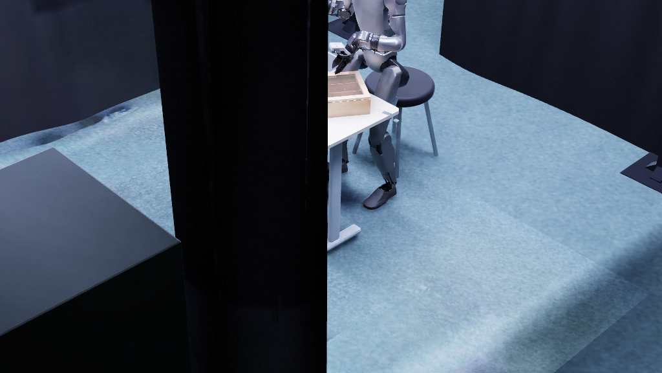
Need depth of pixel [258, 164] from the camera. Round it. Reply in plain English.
Relative to the camera, pixel [258, 164] sits at a depth of 2.7 m.
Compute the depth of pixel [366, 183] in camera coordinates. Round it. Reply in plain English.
Along the camera's viewing axis, pixel [366, 183] is 5.1 m out.
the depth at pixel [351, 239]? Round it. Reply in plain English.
Seen from the camera, pixel [351, 239] lies at a depth of 4.7 m.
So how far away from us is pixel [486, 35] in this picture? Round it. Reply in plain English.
From the lens, pixel [486, 35] is about 5.8 m away.
